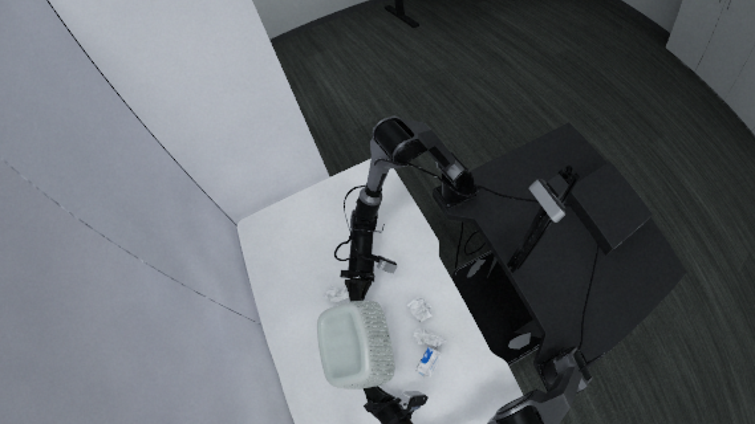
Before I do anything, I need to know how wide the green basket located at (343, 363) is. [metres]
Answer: ~0.162 meters
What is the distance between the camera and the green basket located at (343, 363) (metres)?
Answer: ~0.670 meters
